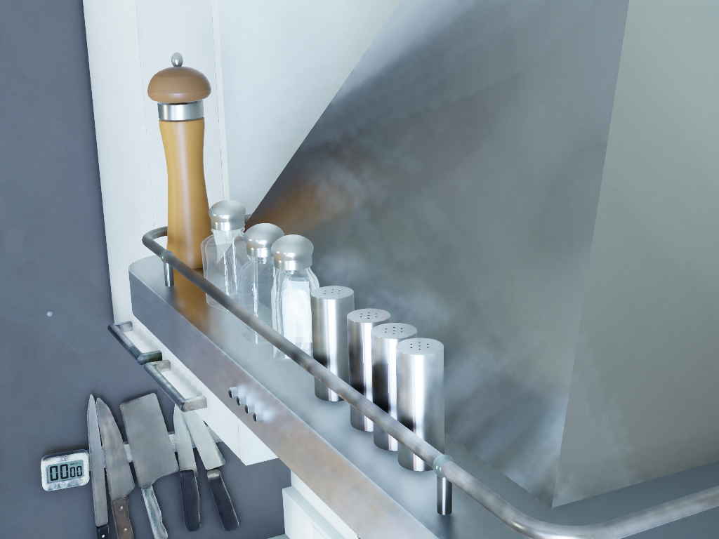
What's the distance from my viewpoint to the point at (314,165)?
Looks like 106 centimetres.
I'd like to know which is nearer the camera: the pepper mill @ (178,113) or the kitchen knife @ (189,500).
The pepper mill, by the look of it.
Camera-to-cleaver @ (137,416) range?
It's roughly 198 centimetres from the lens.
What is the direct line distance between the white timer @ (68,467) and the kitchen knife @ (189,500)?
25 centimetres or so.
Give me the depth of the white timer @ (68,467).
192 centimetres.
how far between the cleaver @ (137,416) and the pepper mill @ (178,113)
98 centimetres
Is distance camera to the point at (108,441) smaller than 90 centimetres? Return a boolean.
false
